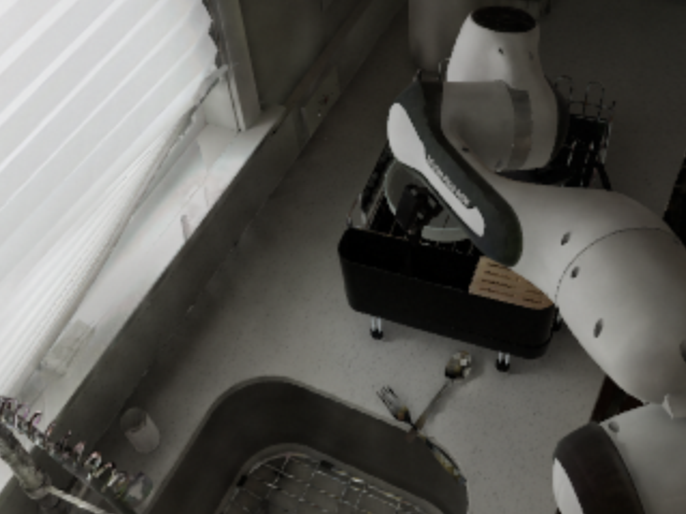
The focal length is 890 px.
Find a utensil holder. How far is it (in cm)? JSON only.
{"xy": [366, 280], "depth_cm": 126.5}
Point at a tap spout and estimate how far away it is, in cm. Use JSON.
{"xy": [33, 484], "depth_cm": 108.4}
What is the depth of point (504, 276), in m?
1.189
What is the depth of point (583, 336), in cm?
68.9
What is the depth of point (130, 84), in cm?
120.4
